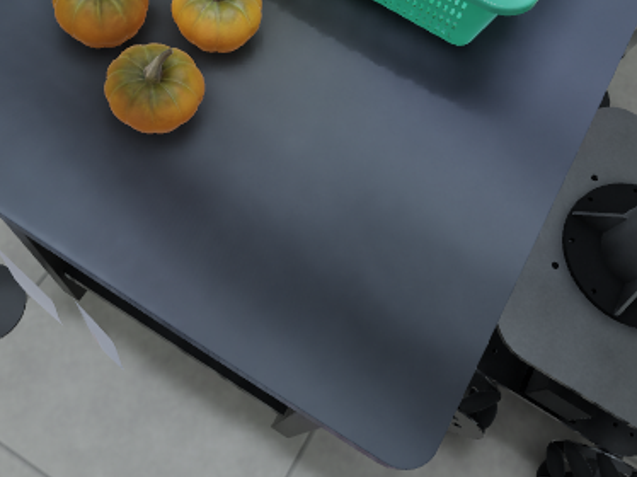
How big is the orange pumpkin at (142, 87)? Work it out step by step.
Physical size ≈ 8.1 cm
Edge pixels: (103, 87), (204, 87)
Size in the image = 204 - 103 = 101 px
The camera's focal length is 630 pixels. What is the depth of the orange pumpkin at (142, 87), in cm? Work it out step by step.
Distance from the camera = focal length · physical size / size in the image = 630 · 8.1 / 101 = 50.5 cm
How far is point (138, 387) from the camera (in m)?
1.179
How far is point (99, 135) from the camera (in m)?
0.542
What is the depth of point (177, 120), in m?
0.513
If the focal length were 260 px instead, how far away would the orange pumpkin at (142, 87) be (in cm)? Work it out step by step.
Distance from the camera = focal length · physical size / size in the image = 260 · 8.1 / 101 = 20.9 cm
